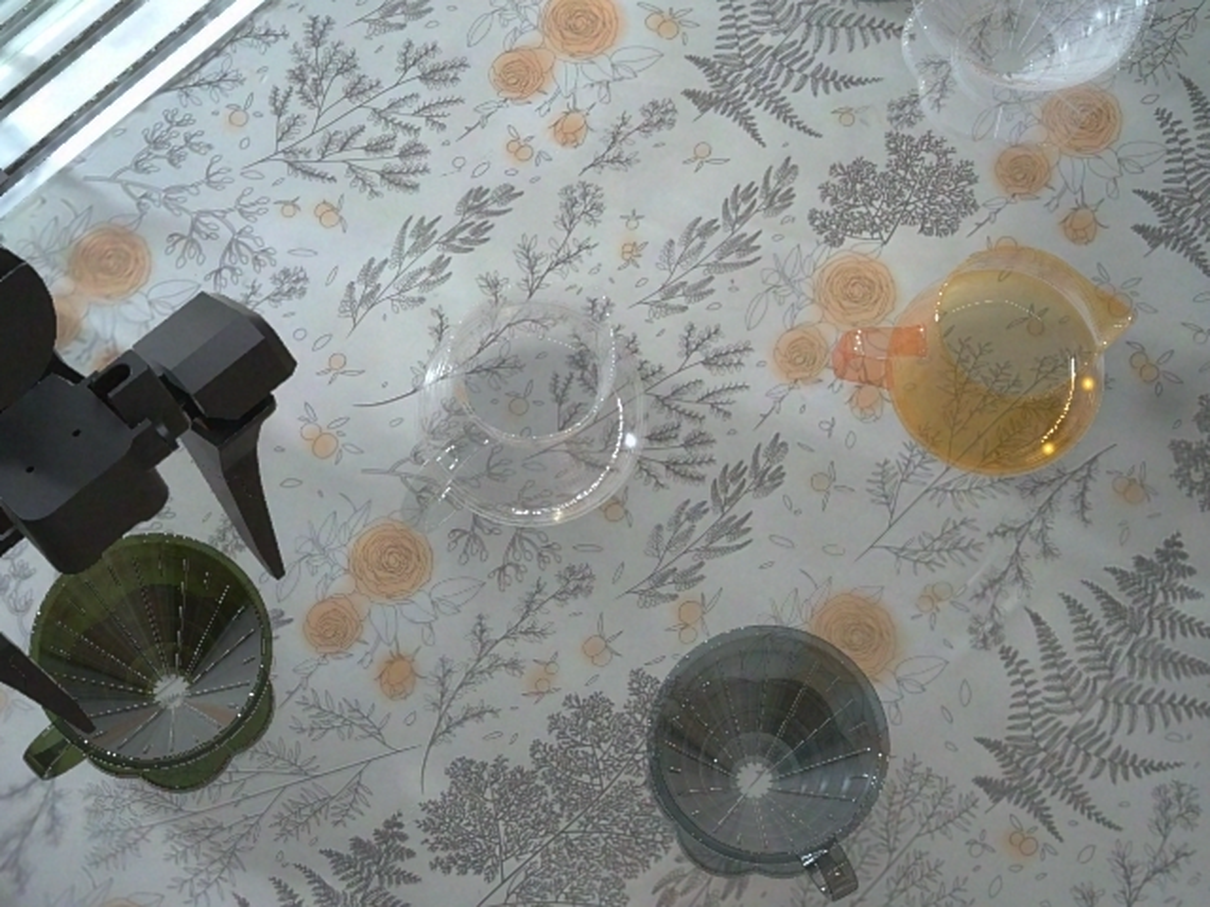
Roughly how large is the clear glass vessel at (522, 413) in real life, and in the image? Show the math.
Real size: about 11.8 cm
Edge pixels: (522, 282), (522, 527)
Size in the image = 527 - 282 = 245 px
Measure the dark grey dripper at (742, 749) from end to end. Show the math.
Real size: about 10.6 cm
Edge pixels: (646, 728), (884, 781)
Size in the image = sqrt((884 - 646)^2 + (781 - 728)^2) = 244 px
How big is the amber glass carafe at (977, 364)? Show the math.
Real size: about 11.0 cm
Edge pixels: (919, 445), (1056, 255)
Size in the image = sqrt((1056 - 919)^2 + (445 - 255)^2) = 234 px
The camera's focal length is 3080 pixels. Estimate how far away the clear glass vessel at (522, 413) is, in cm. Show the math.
Depth = focal length * real size / size in the image = 3080 * 11.8 / 245 = 148.3 cm
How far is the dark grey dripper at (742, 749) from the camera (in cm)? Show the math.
Depth = focal length * real size / size in the image = 3080 * 10.6 / 244 = 133.8 cm
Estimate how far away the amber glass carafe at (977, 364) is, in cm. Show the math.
Depth = focal length * real size / size in the image = 3080 * 11.0 / 234 = 144.8 cm
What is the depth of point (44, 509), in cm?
103.1
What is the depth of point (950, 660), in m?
1.440
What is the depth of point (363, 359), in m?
1.476
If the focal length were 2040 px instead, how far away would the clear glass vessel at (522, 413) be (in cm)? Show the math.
Depth = focal length * real size / size in the image = 2040 * 11.8 / 245 = 98.3 cm
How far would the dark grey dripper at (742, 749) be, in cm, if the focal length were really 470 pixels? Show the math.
Depth = focal length * real size / size in the image = 470 * 10.6 / 244 = 20.4 cm
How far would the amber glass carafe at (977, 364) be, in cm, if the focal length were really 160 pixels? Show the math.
Depth = focal length * real size / size in the image = 160 * 11.0 / 234 = 7.5 cm
